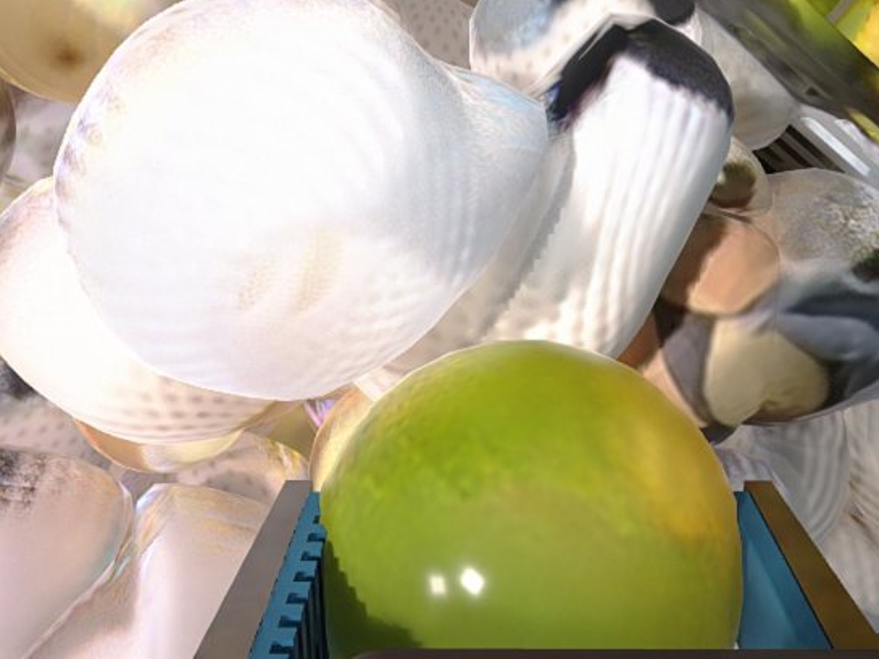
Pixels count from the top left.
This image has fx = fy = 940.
vertical gripper-frame offset to the white net-wrapped fruit @ (255, 226)? (in centimeters)
Answer: 2.9 centimetres up
tcp to the white net-wrapped fruit @ (255, 226) along the approach axis, how far
(in centimeters)
Answer: roughly 6.3 centimetres
side-to-side offset of the white net-wrapped fruit @ (255, 226) from fingertips
(in centimeters)
Answer: 5.0 centimetres left
